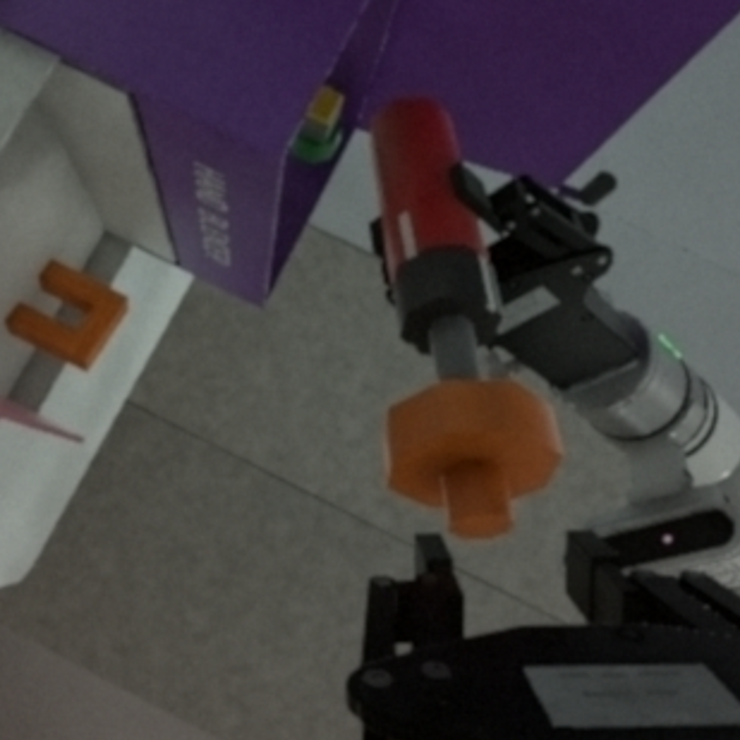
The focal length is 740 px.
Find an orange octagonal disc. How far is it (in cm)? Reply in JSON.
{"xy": [496, 429], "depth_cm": 20.7}
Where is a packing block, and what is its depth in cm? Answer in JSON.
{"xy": [80, 353], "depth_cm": 38.4}
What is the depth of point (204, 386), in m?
1.23
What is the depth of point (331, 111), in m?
0.42
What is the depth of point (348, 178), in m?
0.99
